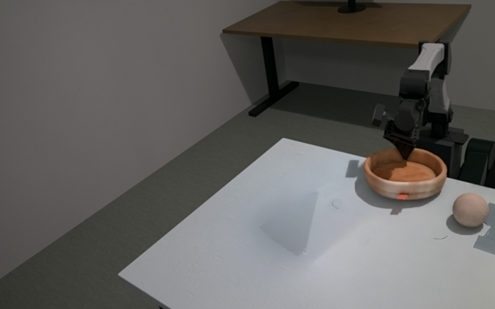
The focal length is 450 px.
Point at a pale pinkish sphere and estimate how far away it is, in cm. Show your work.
Location: (475, 214)
Edge pixels: (470, 192), (470, 227)
Size in pixels = 227 - 192 = 35 px
Actual size ≈ 8.8 cm
Distance = focal length × actual size / size in pixels = 450 × 8.8 / 35 = 113.1 cm
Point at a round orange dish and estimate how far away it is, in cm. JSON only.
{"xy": [396, 174], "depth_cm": 137.2}
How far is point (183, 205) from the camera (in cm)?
278.1
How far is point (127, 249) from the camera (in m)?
2.514
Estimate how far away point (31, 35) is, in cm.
231.8
